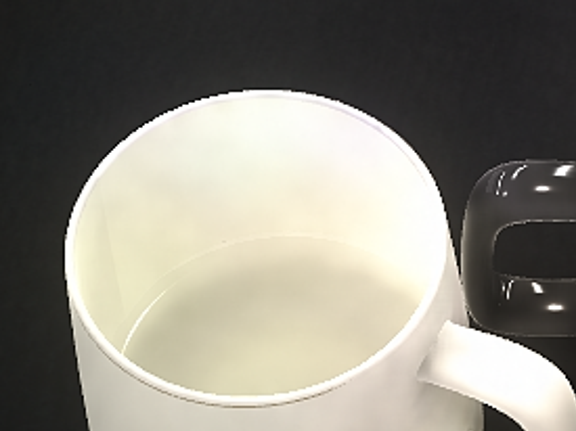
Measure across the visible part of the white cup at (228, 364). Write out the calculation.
Physical size ≈ 8.8 cm
Edge pixels: (88, 417), (460, 278)
Apparent size = √((460 - 88)² + (417 - 278)²) = 397 px
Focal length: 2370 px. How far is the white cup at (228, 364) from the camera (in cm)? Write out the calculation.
Distance from the camera = focal length × physical size / apparent size = 2370 × 8.8 / 397 = 52.5 cm
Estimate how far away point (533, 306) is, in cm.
57.1
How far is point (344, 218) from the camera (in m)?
0.571
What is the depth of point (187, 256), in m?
0.576
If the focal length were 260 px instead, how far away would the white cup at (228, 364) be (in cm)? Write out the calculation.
Distance from the camera = focal length × physical size / apparent size = 260 × 8.8 / 397 = 5.8 cm
